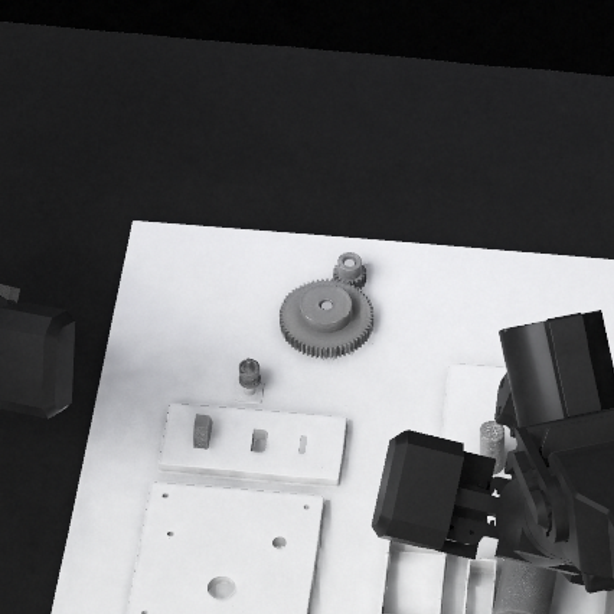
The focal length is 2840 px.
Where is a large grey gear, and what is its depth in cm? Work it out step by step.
Location: (348, 301)
Opposite edges: (279, 318), (373, 318)
Apparent size = 373 - 279 = 94 px
Actual size: about 6.2 cm
Distance from the camera = focal length * actual size / apparent size = 2840 * 6.2 / 94 = 187.3 cm
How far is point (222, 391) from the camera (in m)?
1.869
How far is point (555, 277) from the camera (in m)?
1.935
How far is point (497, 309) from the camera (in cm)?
191.7
